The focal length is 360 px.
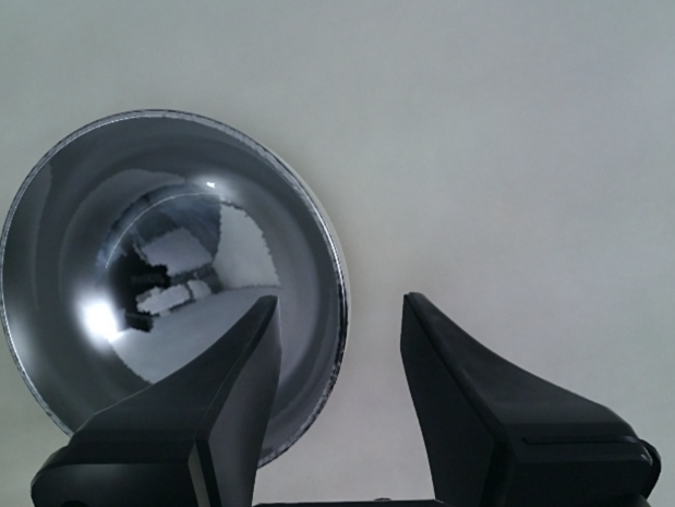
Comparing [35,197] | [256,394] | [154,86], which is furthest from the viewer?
[154,86]

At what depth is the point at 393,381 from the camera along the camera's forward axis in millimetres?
190

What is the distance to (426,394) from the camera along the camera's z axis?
0.094 metres

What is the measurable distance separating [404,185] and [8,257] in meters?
0.167

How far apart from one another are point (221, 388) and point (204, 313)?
13.1 cm

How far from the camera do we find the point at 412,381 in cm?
10.8

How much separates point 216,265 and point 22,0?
18.2cm

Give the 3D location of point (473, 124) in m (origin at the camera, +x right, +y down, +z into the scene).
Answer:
(0.064, -0.061, 0.170)

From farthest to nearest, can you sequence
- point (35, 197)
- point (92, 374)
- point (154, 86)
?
point (154, 86), point (92, 374), point (35, 197)

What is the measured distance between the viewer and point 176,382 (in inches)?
2.86

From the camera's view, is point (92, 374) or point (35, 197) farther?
point (92, 374)

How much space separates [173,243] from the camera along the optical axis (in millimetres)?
186

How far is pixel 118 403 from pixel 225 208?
0.125 m

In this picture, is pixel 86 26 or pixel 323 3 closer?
pixel 323 3

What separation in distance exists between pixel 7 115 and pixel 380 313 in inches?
9.39

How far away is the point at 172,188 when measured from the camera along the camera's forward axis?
6.76 inches

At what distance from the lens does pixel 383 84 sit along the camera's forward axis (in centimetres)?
17.5

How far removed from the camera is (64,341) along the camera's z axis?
161 millimetres

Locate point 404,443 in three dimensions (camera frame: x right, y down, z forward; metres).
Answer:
(0.035, 0.100, 0.192)

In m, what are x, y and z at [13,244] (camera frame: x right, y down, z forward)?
(-0.124, -0.003, 0.141)

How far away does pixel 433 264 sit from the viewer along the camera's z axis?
18.0cm

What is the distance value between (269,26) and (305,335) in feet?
0.500

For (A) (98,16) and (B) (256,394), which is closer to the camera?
(B) (256,394)
